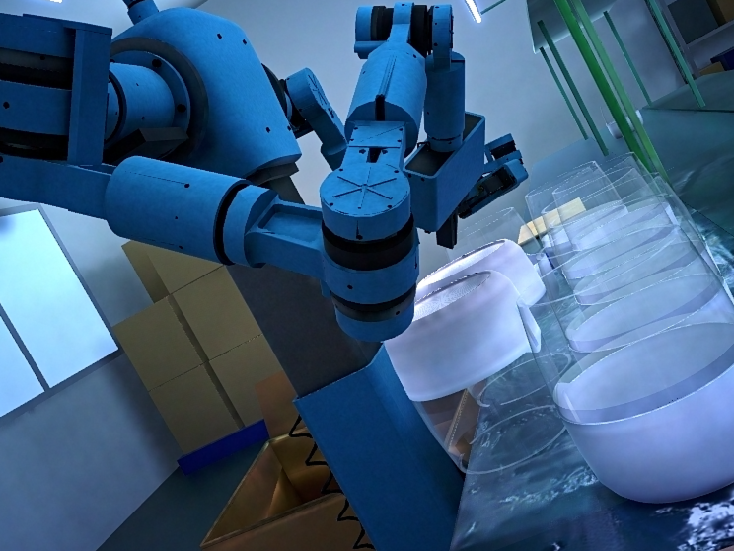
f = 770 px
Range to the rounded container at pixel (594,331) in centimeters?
55.8 centimeters.

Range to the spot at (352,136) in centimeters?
67.4 centimeters.

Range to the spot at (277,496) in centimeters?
210.0 centimeters.

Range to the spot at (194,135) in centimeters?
98.2 centimeters.

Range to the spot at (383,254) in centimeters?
62.2 centimeters.

